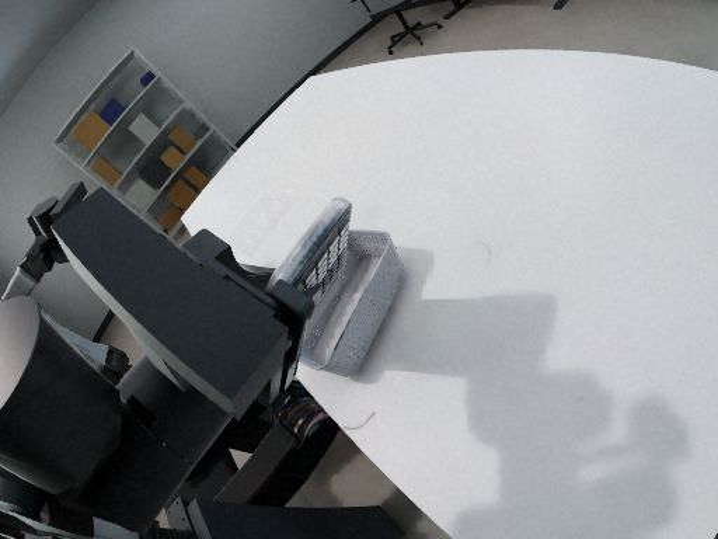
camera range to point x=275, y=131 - 108cm
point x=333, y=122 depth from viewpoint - 85cm
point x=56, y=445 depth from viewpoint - 7cm
